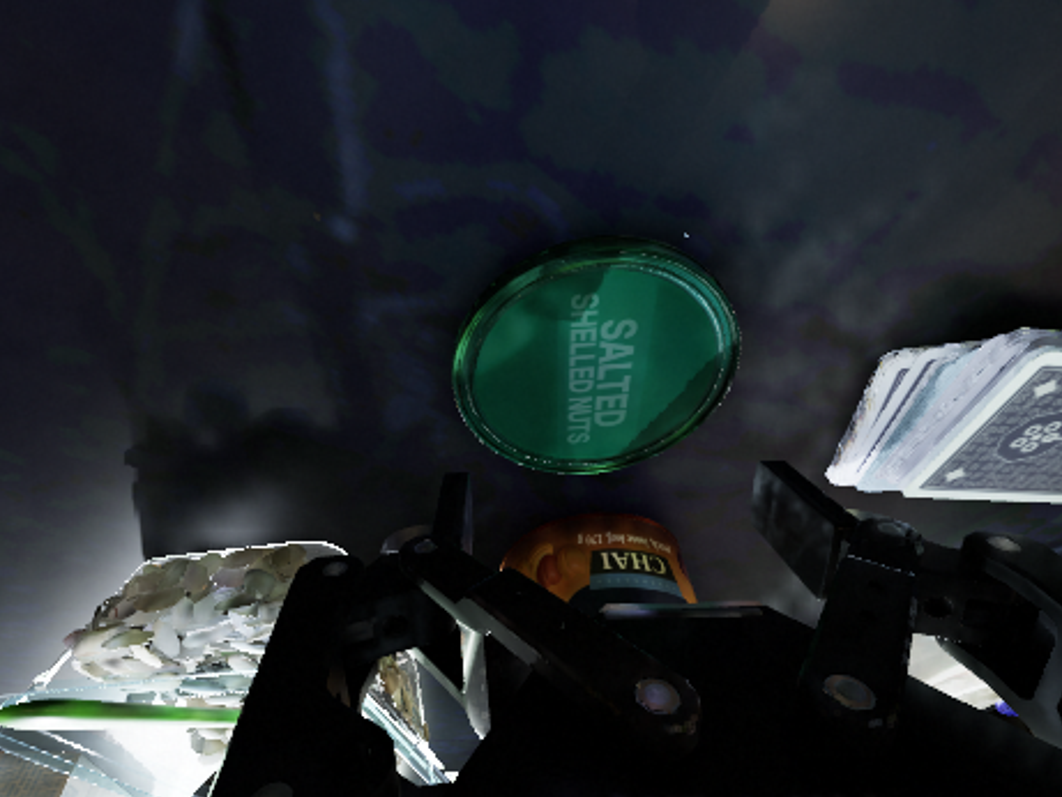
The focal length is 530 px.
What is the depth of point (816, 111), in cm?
11.9
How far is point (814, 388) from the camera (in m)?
0.176
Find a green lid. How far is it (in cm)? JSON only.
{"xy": [630, 355], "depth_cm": 15.7}
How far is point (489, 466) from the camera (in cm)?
19.8
